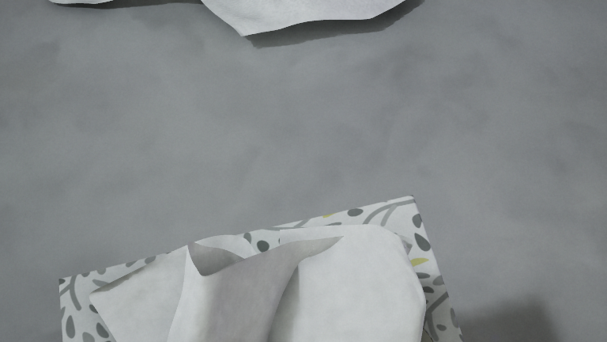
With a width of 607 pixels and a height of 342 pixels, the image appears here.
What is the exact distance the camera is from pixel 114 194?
0.496 metres

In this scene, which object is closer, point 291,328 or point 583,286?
point 291,328

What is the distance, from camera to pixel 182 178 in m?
0.498

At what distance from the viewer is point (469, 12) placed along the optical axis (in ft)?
1.807

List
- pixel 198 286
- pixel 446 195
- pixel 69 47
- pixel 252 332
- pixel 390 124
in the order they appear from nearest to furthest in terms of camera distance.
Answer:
1. pixel 198 286
2. pixel 252 332
3. pixel 446 195
4. pixel 390 124
5. pixel 69 47

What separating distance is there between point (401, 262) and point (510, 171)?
23.9 centimetres

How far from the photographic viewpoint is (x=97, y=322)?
29.7cm

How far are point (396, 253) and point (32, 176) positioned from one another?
0.301 metres

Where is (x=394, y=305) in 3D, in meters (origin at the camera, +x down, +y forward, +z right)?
(0.033, 0.255, 0.023)

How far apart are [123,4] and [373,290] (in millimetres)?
372

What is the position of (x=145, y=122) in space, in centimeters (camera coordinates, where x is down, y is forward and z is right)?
(-2.5, 52.4, -8.1)

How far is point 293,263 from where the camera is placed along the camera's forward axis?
0.823 feet

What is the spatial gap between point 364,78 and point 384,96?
0.055ft

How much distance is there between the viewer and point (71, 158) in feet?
1.686

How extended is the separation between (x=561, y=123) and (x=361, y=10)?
0.390ft

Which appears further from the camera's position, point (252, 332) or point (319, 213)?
point (319, 213)

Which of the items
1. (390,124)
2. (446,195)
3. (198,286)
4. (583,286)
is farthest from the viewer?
(390,124)

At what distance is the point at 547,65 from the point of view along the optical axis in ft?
1.708

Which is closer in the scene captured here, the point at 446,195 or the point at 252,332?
the point at 252,332

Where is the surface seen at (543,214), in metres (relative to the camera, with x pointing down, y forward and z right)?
(0.019, 0.463, 0.108)

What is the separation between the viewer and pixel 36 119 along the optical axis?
53.4 cm

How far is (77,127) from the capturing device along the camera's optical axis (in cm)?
52.7

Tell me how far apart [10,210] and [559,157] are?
0.862 feet
